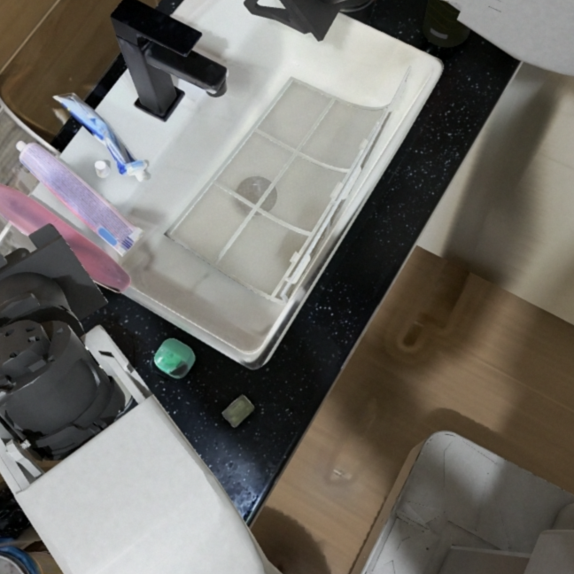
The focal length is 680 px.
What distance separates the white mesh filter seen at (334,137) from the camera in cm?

87 centimeters

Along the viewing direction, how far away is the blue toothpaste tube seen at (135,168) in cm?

74 centimeters

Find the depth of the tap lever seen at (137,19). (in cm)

65 centimeters

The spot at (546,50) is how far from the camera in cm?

52 centimeters

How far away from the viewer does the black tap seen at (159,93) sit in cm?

75 centimeters

